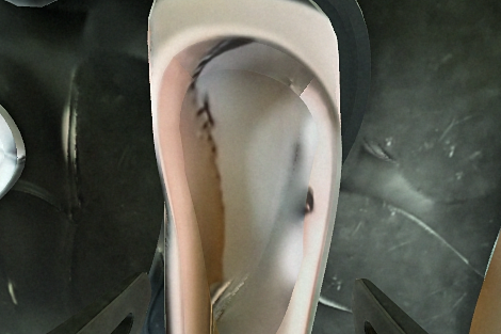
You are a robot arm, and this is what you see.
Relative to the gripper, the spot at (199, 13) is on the left.
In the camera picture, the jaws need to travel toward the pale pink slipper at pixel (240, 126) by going up.
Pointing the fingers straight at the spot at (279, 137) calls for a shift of 1.3 cm to the right and 5.0 cm up.
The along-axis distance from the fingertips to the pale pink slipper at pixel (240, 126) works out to 5.1 cm.
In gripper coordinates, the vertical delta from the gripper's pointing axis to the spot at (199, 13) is 9.8 cm up.
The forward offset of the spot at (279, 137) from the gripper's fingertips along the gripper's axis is 4.9 cm.
